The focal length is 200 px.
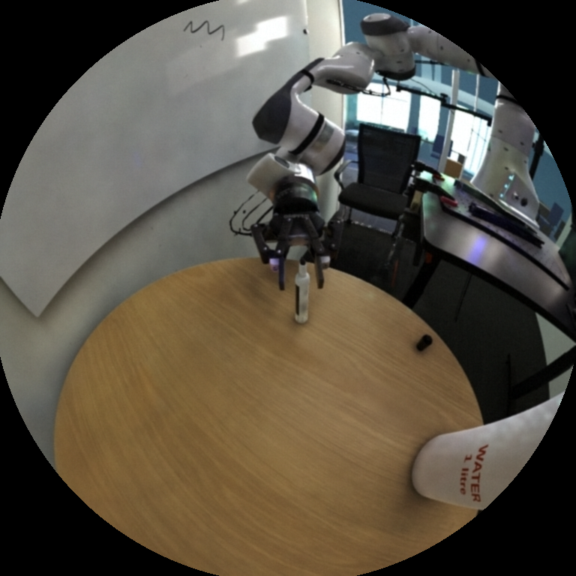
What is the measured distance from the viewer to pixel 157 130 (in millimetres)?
272

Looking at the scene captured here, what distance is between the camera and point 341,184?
3.955 ft

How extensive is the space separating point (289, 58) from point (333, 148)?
26.03 inches

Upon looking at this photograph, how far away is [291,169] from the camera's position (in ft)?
0.961

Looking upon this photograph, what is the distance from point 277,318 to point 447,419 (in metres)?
0.301

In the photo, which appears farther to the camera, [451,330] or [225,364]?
[451,330]

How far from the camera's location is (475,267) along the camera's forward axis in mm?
201

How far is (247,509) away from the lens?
129mm

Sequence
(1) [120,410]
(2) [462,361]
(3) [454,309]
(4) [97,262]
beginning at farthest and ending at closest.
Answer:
(3) [454,309], (2) [462,361], (4) [97,262], (1) [120,410]

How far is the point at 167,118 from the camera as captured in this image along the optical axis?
10.76 inches

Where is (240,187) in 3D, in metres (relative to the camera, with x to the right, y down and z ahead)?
(-0.158, -0.333, 0.610)

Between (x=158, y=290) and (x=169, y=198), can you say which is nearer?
(x=158, y=290)

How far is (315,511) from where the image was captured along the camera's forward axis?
0.127 metres

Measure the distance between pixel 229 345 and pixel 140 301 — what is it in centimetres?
23.5

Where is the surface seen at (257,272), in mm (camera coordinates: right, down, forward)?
(-57, -29, 377)

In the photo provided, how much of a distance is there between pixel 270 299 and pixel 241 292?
55mm

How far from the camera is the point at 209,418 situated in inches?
8.25
